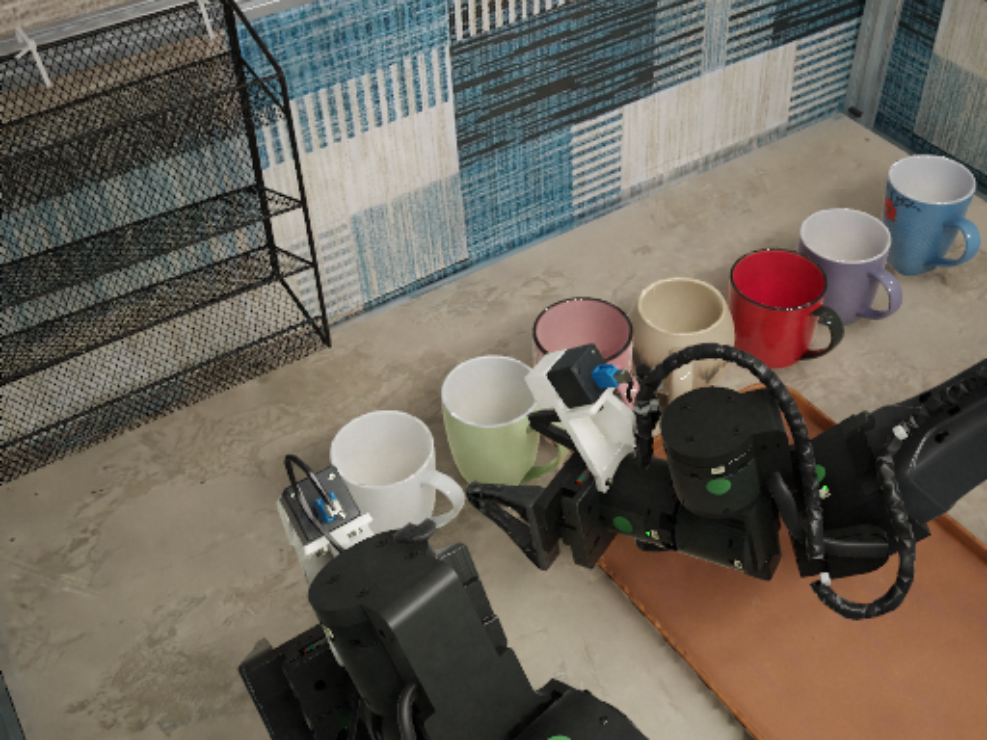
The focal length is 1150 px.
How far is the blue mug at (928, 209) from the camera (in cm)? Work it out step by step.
Real size ≈ 11.8 cm
Edges: (923, 154), (934, 268)
Apparent size = √((934 - 923)² + (268 - 154)²) = 115 px
Distance = focal length × real size / apparent size = 1150 × 11.8 / 115 = 118.0 cm
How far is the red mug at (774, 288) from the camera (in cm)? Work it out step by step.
Real size ≈ 11.4 cm
Edges: (762, 248), (797, 362)
Apparent size = √((797 - 762)² + (362 - 248)²) = 119 px
Distance = focal length × real size / apparent size = 1150 × 11.4 / 119 = 110.2 cm
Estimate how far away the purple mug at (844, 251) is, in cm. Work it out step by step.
Real size ≈ 11.5 cm
Edges: (836, 208), (859, 321)
Apparent size = √((859 - 836)² + (321 - 208)²) = 115 px
Distance = focal length × real size / apparent size = 1150 × 11.5 / 115 = 115.0 cm
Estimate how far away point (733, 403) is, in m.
0.689
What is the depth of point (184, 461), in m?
1.070
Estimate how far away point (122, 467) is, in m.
1.068
